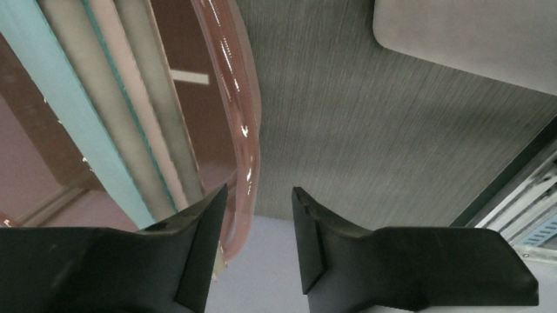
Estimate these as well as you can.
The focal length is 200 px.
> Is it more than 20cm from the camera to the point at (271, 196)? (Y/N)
Y
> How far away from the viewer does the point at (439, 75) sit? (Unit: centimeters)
21.9cm
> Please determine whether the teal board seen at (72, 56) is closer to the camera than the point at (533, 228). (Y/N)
Y
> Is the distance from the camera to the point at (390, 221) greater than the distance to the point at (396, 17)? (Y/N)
Y
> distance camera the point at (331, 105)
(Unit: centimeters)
24.9cm
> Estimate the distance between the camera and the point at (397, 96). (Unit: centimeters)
23.5cm
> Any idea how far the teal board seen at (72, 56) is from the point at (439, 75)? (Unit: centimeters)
30.6cm
